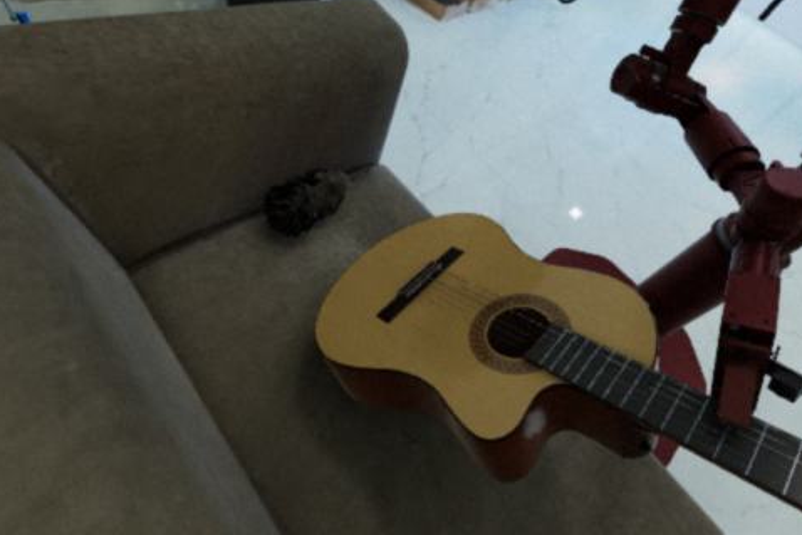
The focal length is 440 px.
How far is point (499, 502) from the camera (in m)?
0.702
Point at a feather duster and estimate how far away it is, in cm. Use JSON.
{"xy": [304, 210], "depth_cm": 81.6}
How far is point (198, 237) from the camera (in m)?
0.838
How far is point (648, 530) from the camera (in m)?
0.759
